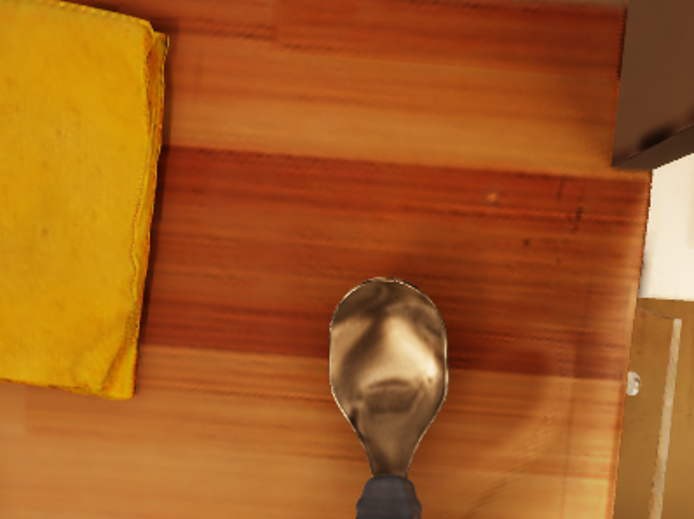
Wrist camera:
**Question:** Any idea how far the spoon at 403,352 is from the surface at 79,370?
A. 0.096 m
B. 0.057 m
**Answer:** A

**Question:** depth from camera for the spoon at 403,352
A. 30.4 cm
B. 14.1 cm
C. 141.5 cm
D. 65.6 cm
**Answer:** B

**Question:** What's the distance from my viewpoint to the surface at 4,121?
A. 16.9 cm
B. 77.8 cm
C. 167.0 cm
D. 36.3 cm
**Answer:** A

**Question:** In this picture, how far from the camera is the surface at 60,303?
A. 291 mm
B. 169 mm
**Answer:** B

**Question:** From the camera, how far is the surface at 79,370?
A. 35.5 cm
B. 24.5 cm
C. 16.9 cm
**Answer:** C

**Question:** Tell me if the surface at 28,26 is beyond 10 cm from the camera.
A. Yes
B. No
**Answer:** A

